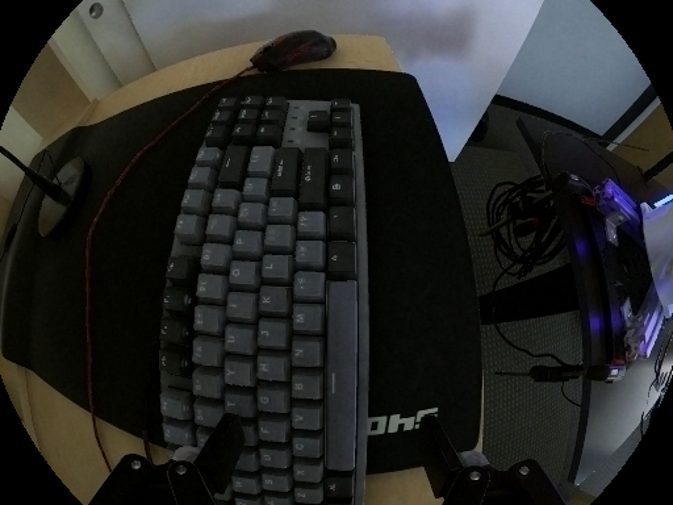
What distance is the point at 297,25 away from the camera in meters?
0.48

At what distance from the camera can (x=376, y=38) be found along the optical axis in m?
0.29

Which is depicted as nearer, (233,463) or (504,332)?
(233,463)

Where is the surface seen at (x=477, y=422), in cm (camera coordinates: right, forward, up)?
(10.6, 13.3, -12.8)

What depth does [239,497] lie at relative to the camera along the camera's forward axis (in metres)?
0.09

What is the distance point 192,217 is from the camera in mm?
139

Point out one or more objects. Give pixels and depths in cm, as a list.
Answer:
- black mic (76, 186): 17.0 cm
- dark cable (153, 355): 14.0 cm

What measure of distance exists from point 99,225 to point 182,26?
672 mm

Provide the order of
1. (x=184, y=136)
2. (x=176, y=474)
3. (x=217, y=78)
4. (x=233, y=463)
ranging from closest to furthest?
1. (x=176, y=474)
2. (x=233, y=463)
3. (x=184, y=136)
4. (x=217, y=78)

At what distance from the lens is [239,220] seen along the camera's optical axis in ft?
0.47

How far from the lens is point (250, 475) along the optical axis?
9.7 cm

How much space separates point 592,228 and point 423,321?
0.31 m

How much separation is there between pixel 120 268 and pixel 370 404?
0.24 metres

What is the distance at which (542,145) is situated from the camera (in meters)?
0.26

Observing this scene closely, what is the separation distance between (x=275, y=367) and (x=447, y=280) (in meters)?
0.13

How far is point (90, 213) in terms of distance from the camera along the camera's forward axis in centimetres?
18.1

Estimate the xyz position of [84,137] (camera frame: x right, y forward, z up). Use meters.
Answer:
(-0.423, 0.224, 0.193)

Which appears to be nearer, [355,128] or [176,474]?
[176,474]
